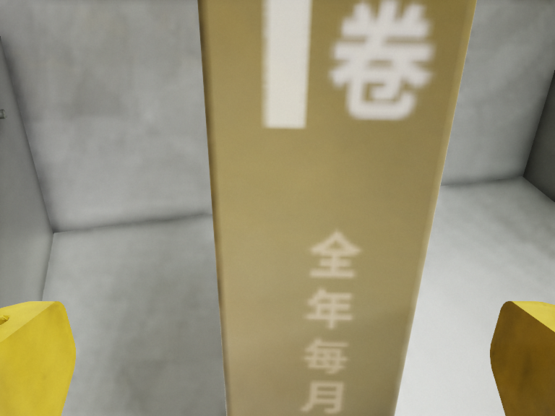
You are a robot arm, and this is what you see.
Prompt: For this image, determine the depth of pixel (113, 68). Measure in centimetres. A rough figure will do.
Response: The depth of pixel (113, 68) is 32 centimeters.

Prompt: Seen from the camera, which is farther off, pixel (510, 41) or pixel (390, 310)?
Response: Comparing pixel (390, 310) and pixel (510, 41), the more distant object is pixel (510, 41).

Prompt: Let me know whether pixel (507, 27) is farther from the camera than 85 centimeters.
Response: no

